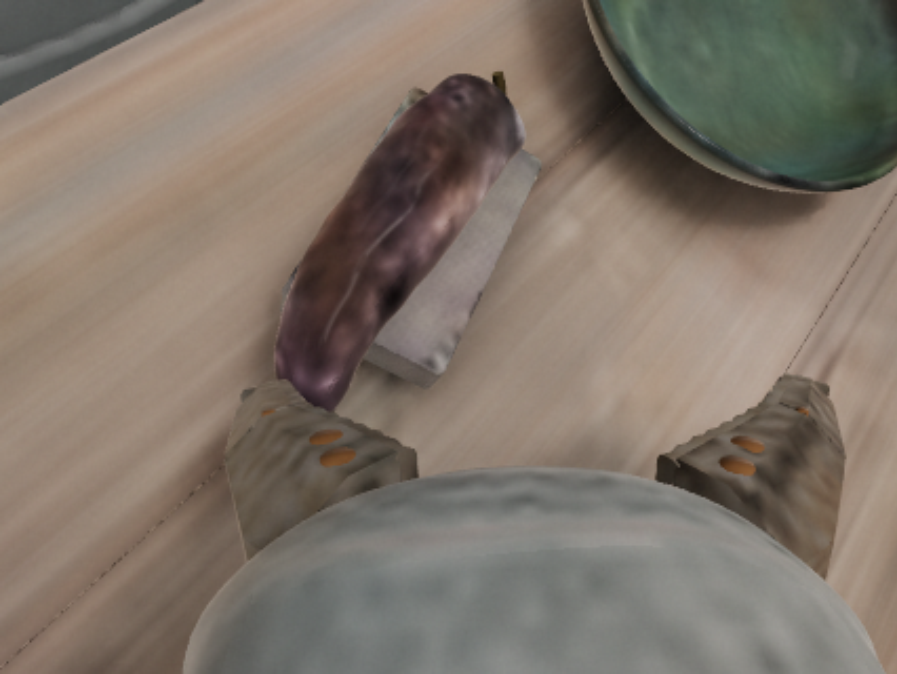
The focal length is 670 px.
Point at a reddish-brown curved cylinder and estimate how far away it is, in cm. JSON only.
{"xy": [390, 241], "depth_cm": 21.5}
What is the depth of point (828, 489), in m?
0.142
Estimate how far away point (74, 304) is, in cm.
22.8
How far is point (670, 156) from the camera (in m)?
0.346
